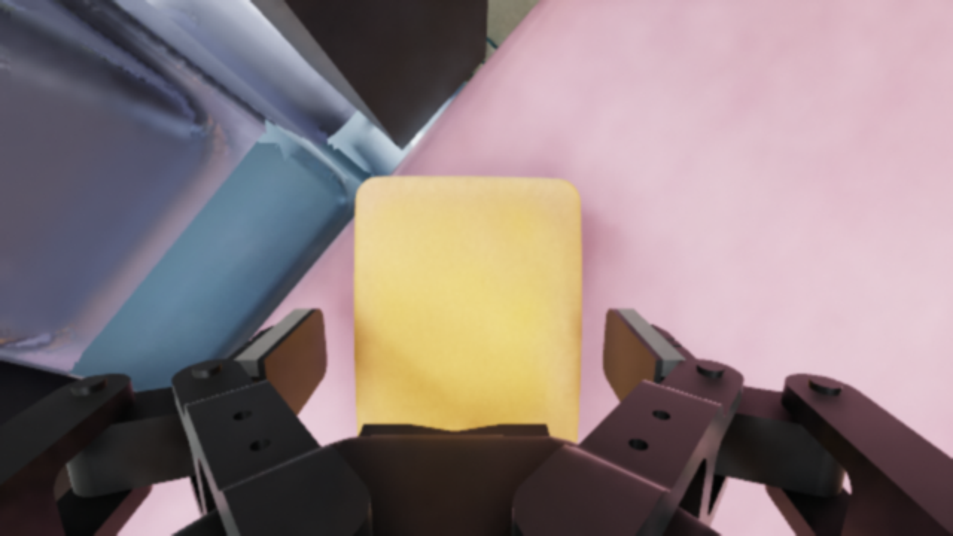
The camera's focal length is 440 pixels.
**Move the end effector until it points at the spot at (597, 151) — how far in each direction, sideways and vertical?**
right 50 mm / up 56 mm

**How far is the fingertip position from the spot at (649, 167)?**
95 mm

**Distance and direction, both horizontal and vertical, from the gripper's aim to the spot at (493, 81)?**
right 10 mm / up 81 mm

